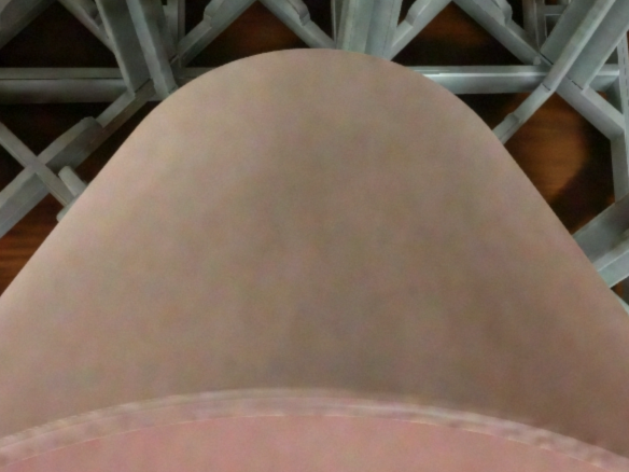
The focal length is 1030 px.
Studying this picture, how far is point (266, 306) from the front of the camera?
6.1cm

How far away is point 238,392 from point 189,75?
21.7 cm

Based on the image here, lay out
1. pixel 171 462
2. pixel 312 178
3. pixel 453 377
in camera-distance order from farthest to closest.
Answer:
1. pixel 171 462
2. pixel 312 178
3. pixel 453 377

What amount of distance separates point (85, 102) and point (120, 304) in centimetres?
22.5

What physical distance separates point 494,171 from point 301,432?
6.5 centimetres

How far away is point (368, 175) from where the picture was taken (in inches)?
3.24

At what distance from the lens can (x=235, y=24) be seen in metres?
0.287

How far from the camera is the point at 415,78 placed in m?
0.121

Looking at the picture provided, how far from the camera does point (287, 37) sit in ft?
0.941

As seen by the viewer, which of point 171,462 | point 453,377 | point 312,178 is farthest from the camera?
point 171,462

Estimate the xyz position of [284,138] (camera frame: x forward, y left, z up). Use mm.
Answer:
(90, 3, 9)

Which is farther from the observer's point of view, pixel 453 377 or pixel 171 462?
pixel 171 462

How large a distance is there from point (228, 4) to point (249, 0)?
1.1 cm

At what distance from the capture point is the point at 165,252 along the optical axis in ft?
0.232

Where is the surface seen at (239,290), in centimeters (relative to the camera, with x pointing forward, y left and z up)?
(6.3, 0.5, -0.3)

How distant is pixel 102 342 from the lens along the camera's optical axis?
2.39 inches

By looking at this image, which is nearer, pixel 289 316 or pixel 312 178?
pixel 289 316

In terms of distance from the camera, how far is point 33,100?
27.5 centimetres

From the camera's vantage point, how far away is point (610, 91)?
10.72 inches

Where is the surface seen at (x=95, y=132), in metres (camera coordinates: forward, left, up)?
(0.257, 0.054, 0.026)

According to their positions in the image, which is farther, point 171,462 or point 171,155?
point 171,462

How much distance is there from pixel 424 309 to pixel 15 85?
0.223 meters
